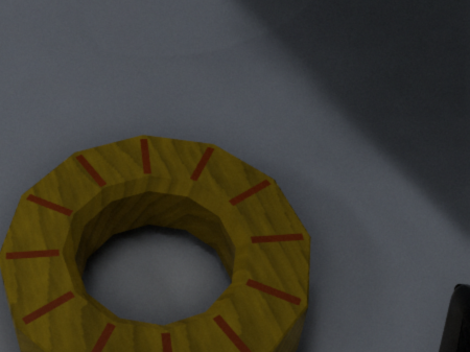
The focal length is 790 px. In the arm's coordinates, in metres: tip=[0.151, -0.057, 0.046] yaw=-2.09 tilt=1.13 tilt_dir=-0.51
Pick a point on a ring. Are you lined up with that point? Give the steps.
Ring: pixel (47, 221)
Going straight down, the gripper lands: below the picture
Gap right in the picture ≈ -0.018 m
Gap up in the picture ≈ 0.033 m
Picture right, in the arm's axes = (cos(yaw), sin(yaw)) = (cos(-2.09), sin(-2.09)) = (-0.496, -0.868)
Picture up, in the arm's axes = (-sin(yaw), cos(yaw)) = (0.868, -0.496)
Move = gap right × picture right + gap up × picture up = -0.018 × (-0.496, -0.868) + 0.033 × (0.868, -0.496) = (0.038, -0.001) m
Goal = tip + move = (0.151, -0.057) + (0.038, -0.001) = (0.189, -0.058) m
Distance to move = √(0.038² + (-0.001)²) = 0.038 m
Lined up (within 0.02 m)? 0.038 ≥ 0.02, so no
